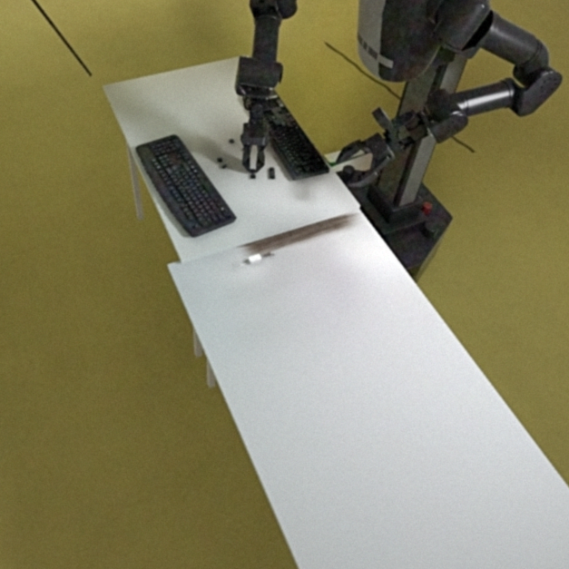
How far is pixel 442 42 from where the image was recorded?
4.821 feet

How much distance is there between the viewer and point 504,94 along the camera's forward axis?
1.622 meters

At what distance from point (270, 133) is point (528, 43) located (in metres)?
0.831

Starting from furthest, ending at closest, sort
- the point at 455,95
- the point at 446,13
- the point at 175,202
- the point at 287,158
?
the point at 287,158, the point at 175,202, the point at 455,95, the point at 446,13

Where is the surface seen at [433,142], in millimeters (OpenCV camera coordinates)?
(524, -507, 2082)

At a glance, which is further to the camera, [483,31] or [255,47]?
[255,47]

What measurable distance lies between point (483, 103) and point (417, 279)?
3.281 ft

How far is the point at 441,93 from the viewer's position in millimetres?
1627

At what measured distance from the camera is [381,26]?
160.7cm

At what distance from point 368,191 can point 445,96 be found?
0.809 m

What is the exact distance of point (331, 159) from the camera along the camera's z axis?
3.028 meters

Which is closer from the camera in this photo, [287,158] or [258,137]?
[258,137]

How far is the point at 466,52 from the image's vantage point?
1492 mm

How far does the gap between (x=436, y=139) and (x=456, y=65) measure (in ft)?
1.184

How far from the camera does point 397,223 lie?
2.364 m

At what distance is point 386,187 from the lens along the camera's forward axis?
231.5cm

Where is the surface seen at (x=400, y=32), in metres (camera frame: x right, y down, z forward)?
(0.314, -0.685, 1.569)
